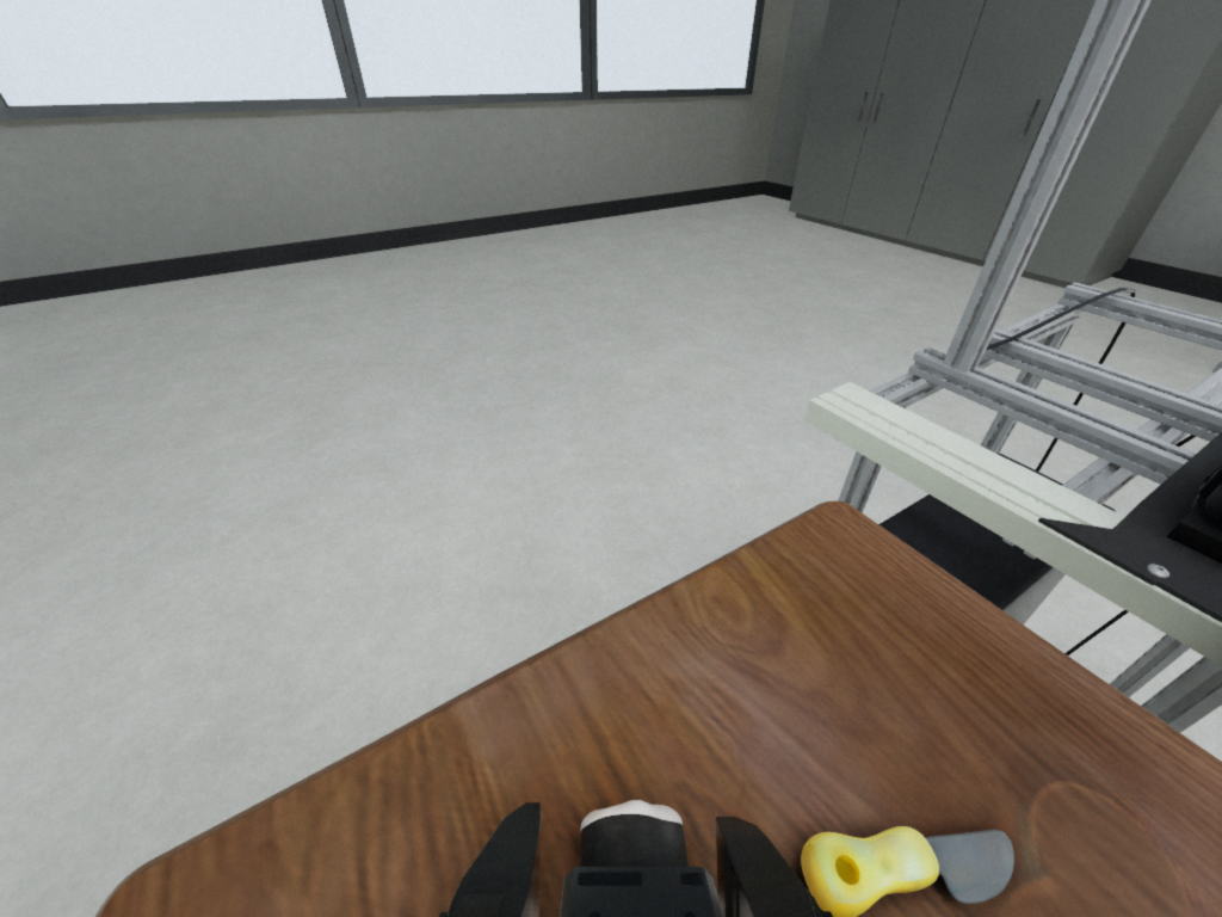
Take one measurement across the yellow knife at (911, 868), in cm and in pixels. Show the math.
True size ≈ 7.8 cm
Opposite edges: (804, 877), (1014, 860)
Size in the image = √((1014 - 804)² + (877 - 860)²) = 211 px
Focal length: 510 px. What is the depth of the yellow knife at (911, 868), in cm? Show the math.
Distance from the camera = focal length · true size / size in the image = 510 · 7.8 / 211 = 18.9 cm
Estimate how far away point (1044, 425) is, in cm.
38.8
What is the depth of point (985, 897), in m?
0.175
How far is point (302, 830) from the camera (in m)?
0.197
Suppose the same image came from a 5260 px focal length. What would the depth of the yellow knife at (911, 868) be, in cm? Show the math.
Distance from the camera = focal length · true size / size in the image = 5260 · 7.8 / 211 = 194.4 cm
